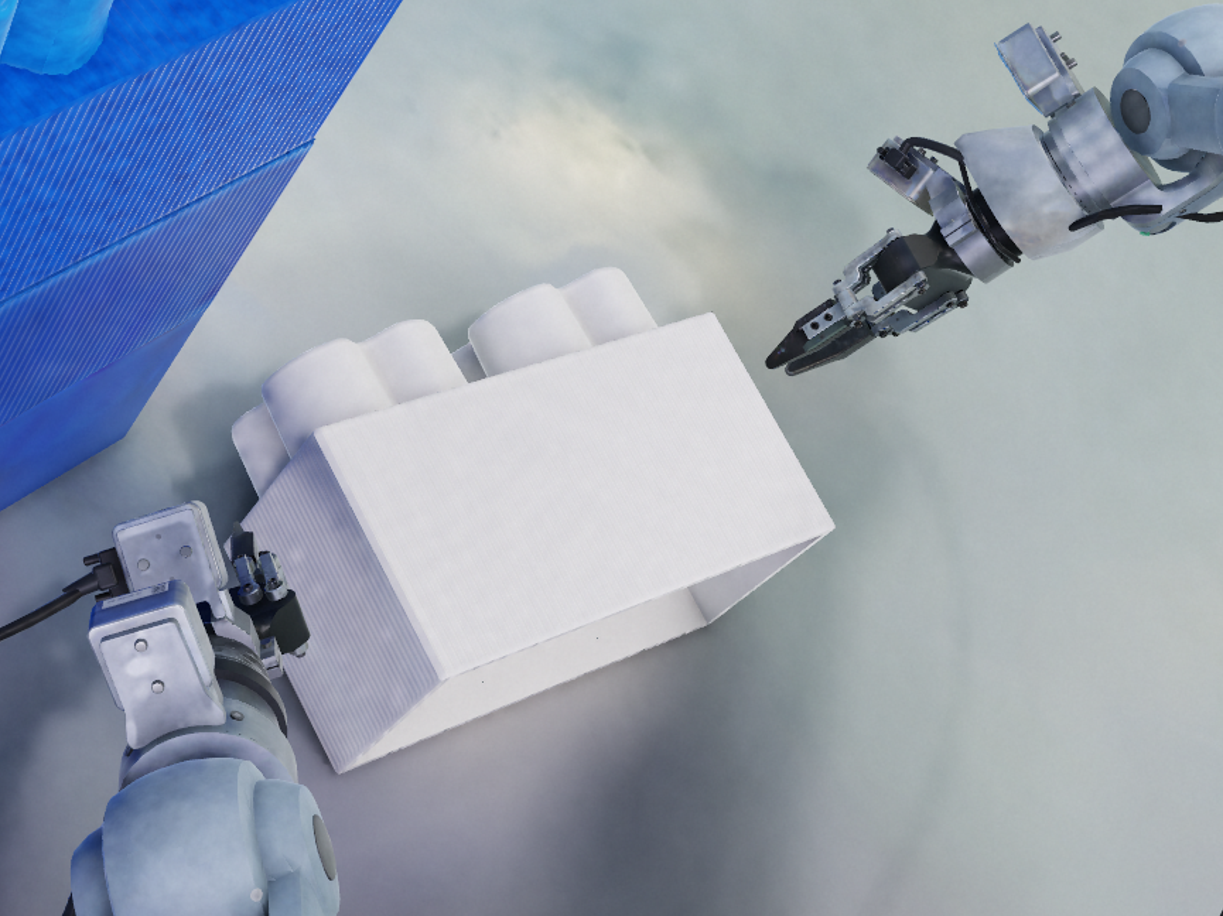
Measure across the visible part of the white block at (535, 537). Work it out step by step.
Real size ≈ 21.5 cm
Endpoints: (459, 349), (590, 672)
Size in pixels = √((590 − 459)² + (672 − 349)²) = 349 px
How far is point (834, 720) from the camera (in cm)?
140.9
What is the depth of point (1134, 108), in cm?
124.2
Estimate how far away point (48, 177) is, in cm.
82.7
